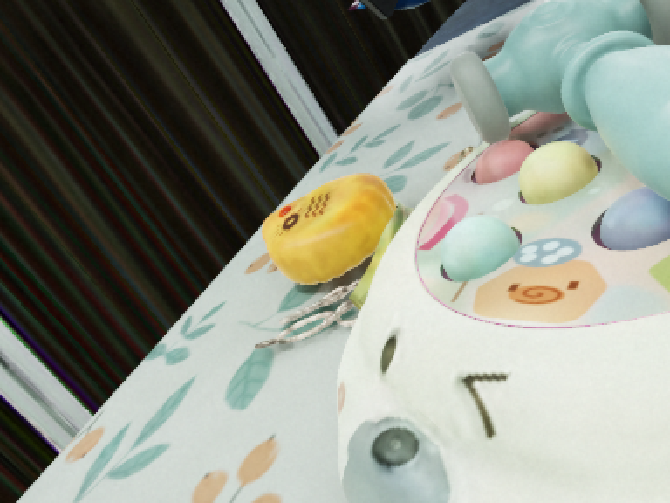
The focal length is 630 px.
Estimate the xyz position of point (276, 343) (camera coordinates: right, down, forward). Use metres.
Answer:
(-0.029, 0.045, 0.308)

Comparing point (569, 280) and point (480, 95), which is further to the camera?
point (480, 95)

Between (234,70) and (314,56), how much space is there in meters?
0.124

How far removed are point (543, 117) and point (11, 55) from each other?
2.387 ft

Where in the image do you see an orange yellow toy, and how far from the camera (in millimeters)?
[327,243], 318 millimeters

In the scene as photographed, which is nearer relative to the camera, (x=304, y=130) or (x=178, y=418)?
(x=178, y=418)

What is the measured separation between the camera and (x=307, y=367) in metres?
0.283

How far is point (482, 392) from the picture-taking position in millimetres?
143

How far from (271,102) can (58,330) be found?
434 mm

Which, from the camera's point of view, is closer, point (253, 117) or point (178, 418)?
point (178, 418)

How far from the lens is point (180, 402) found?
0.324m

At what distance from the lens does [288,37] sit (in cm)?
92.2

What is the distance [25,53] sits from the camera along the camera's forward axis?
2.511 feet

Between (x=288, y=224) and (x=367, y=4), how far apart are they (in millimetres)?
203

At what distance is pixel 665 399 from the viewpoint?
0.116 metres

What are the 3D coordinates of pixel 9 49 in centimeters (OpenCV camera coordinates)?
(-39.5, -24.4, 75.6)

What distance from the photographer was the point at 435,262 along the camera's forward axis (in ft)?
0.633

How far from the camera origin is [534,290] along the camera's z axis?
15.5cm
